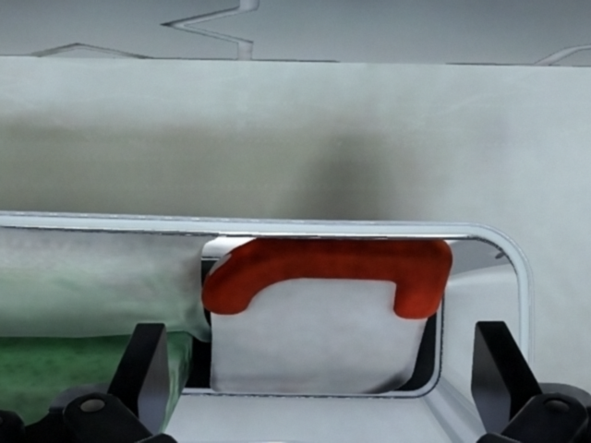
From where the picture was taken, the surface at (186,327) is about 0.27 metres away.
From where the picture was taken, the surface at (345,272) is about 0.24 metres away.
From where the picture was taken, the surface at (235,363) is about 0.27 metres away.
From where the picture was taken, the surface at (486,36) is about 0.25 metres away.
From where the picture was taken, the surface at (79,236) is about 0.23 metres away.
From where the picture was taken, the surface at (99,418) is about 0.16 metres away.
